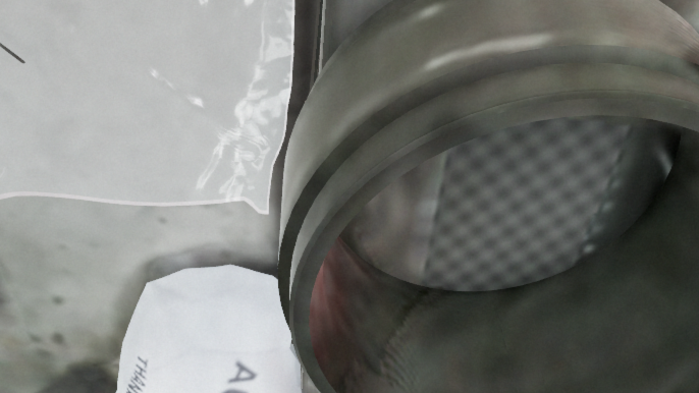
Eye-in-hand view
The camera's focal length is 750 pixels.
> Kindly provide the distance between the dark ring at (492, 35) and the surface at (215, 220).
about 17.1 centimeters
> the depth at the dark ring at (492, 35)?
about 15.0 centimeters
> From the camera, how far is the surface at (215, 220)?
about 29.4 centimeters
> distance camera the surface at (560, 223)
about 23.5 centimeters
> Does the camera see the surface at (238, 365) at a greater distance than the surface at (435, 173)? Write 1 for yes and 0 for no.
1
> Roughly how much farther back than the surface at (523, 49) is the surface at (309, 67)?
about 11.3 centimeters
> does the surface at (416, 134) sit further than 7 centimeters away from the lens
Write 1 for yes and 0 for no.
1
